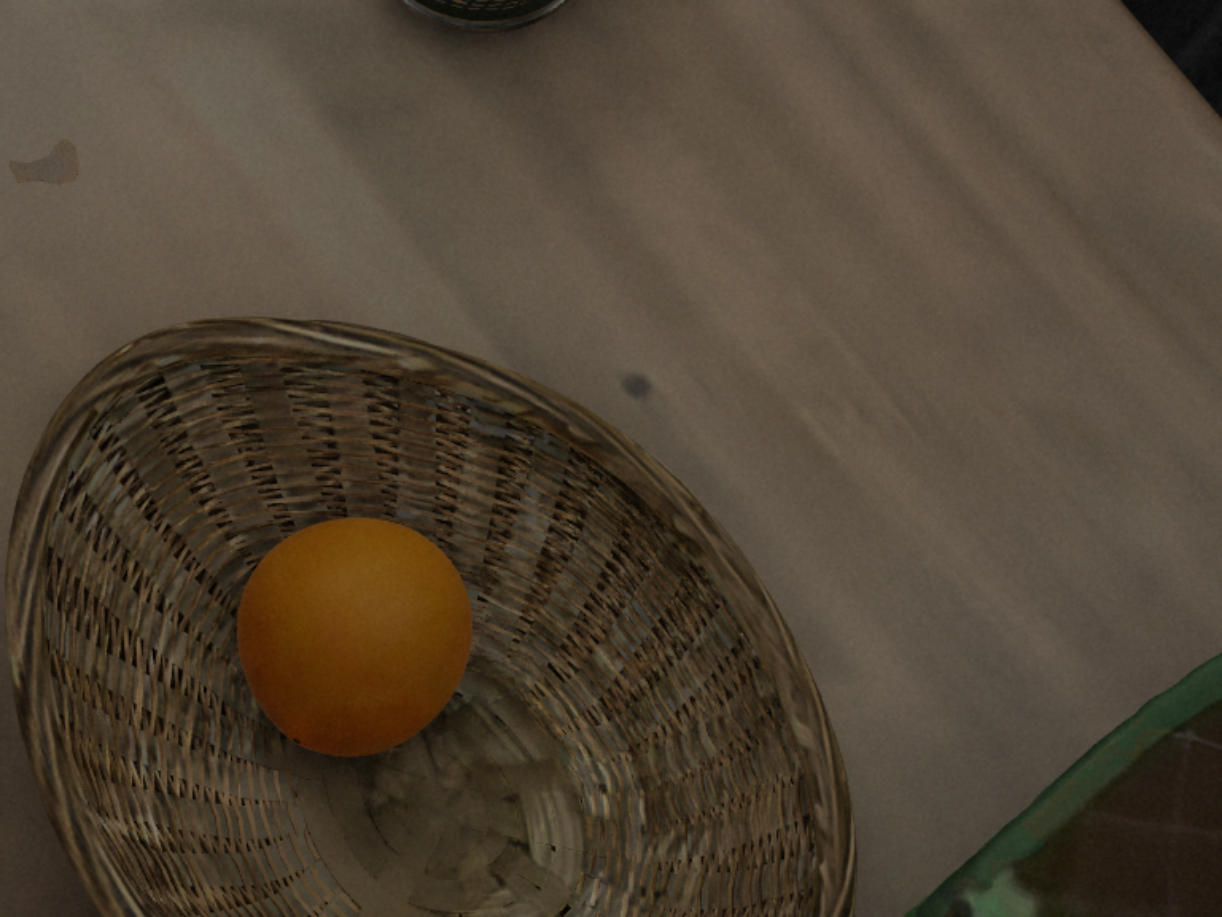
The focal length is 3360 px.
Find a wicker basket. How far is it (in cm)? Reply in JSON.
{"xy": [484, 852], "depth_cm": 82.4}
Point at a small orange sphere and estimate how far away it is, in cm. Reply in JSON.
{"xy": [363, 650], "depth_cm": 79.5}
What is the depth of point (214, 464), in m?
0.833
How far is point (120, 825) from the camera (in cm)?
79.3
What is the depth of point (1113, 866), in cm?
77.2
